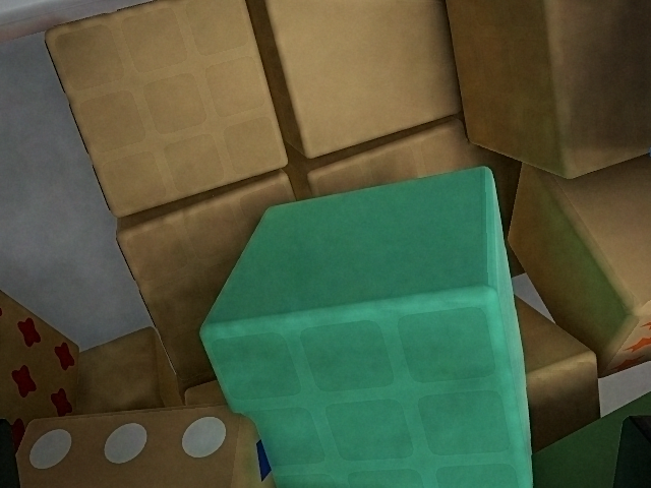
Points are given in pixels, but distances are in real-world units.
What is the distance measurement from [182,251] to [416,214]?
0.08 meters

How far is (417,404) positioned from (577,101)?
81 millimetres

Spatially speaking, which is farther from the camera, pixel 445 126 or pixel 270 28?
pixel 445 126

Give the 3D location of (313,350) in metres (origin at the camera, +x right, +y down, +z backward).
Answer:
(-0.002, 0.021, -0.132)

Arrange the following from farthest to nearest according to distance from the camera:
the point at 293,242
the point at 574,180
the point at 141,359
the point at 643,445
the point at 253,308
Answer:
the point at 141,359 > the point at 574,180 > the point at 293,242 > the point at 253,308 > the point at 643,445

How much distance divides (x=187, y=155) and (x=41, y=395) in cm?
8.6

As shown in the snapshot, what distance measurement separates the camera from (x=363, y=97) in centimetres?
20.3

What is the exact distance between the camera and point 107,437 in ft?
0.48

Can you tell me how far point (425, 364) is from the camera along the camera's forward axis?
128 mm

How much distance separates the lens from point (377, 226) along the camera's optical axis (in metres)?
0.15

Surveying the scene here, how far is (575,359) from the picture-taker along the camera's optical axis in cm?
18.4

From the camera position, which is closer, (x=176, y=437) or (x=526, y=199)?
(x=176, y=437)

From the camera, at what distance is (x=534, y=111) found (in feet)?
0.55

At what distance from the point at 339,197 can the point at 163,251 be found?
6.2 centimetres

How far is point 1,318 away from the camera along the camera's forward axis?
20.2 cm

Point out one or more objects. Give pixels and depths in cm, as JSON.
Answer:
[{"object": "mint puzzle cube", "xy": [342, 352], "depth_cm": 13.0}]

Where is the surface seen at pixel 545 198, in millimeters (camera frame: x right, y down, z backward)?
(60, -12, -184)

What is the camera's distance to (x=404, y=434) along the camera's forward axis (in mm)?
137
